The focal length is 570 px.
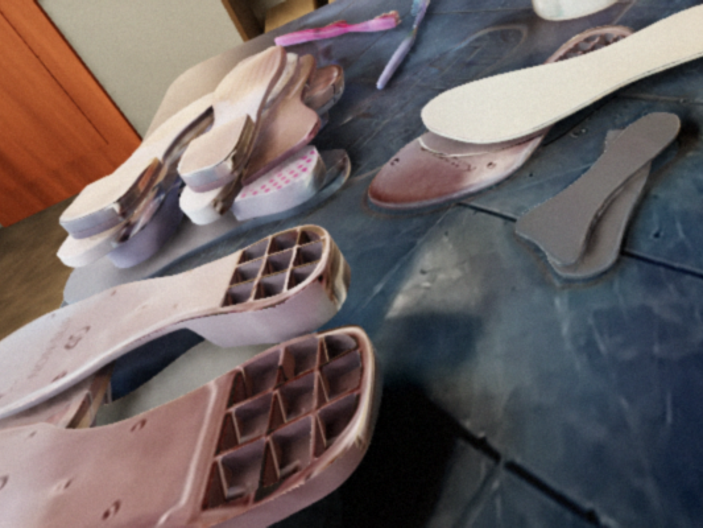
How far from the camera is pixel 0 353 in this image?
0.389 m

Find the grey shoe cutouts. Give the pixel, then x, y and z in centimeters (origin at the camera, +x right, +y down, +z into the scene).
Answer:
(571, 225), at (12.4, -2.2, 32.0)

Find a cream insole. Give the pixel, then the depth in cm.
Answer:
(563, 86), 40.3 cm

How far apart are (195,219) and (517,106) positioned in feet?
0.847

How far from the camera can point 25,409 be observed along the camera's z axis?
341 millimetres

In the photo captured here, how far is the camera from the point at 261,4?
7.304 ft

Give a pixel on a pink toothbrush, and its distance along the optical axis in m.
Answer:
(388,24), 0.629 m

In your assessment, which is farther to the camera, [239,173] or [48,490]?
[239,173]

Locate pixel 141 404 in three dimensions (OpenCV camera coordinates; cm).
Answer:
(-12.5, 8.4, 33.6)

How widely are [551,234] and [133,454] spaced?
0.807ft

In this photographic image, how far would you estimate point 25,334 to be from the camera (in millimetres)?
395

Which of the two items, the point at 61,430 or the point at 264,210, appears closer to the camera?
the point at 61,430

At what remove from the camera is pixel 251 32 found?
2.043m

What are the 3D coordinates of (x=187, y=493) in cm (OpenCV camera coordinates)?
(-6.8, 9.4, 23.3)

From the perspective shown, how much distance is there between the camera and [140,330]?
0.332m

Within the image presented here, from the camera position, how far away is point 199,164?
1.441 feet

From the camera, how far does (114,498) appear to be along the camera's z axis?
24.1 cm

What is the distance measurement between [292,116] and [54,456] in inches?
12.28

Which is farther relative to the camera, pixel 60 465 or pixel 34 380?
pixel 34 380

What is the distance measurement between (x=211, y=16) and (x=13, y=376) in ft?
7.141
